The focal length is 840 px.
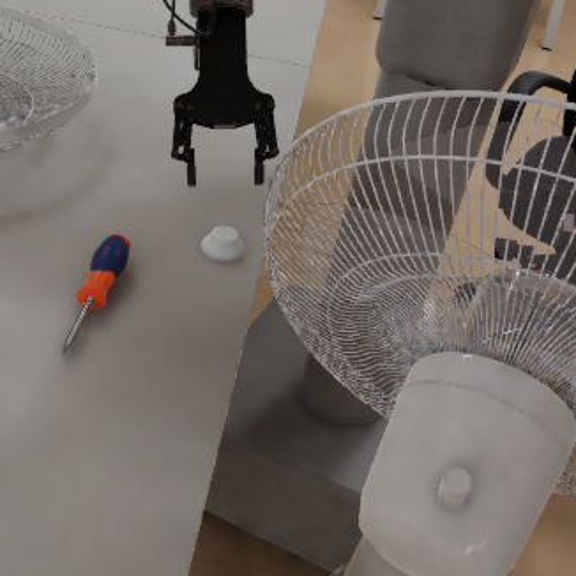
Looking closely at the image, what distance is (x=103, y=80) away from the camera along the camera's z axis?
129.1cm

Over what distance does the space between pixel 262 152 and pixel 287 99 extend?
61.2cm

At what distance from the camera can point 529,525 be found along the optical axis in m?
0.531

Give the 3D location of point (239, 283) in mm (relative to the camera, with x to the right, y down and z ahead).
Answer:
(-55, -4, 931)

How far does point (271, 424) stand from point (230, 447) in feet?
0.288

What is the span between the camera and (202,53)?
29.40 inches

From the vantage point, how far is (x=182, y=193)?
3.493 feet

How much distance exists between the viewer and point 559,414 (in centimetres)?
54.7

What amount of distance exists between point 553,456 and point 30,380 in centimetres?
46.0

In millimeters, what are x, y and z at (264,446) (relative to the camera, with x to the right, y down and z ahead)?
(-41, 271, 1416)

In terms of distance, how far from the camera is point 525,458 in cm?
52.8

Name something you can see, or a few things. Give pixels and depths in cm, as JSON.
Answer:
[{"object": "white fan stand", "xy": [470, 502], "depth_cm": 50.9}]

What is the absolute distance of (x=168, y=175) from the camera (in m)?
1.094

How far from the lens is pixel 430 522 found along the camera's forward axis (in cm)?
50.7
